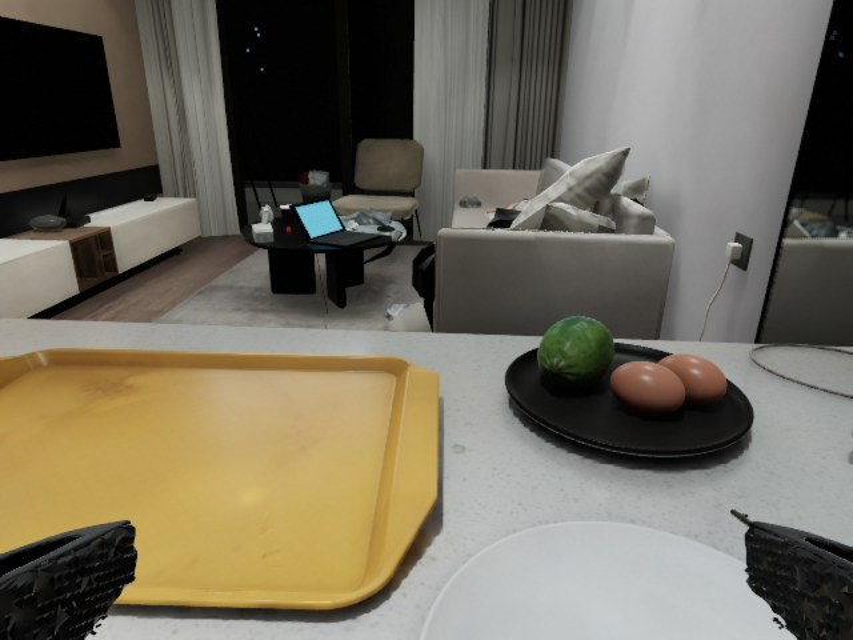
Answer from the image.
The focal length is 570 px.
The green fruit at column 583, row 358 is roughly 67 mm across.
Measured from the camera, the green fruit at column 583, row 358 is 477 mm away.
